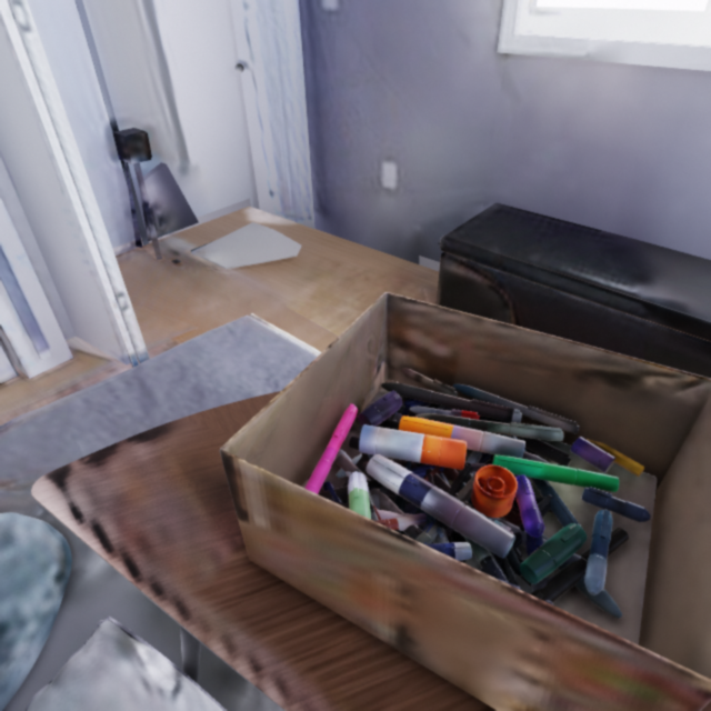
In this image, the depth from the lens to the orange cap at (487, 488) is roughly 32cm.
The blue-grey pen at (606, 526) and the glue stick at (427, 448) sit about 11cm from each other.
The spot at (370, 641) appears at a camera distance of 30cm.
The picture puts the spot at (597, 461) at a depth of 34cm.
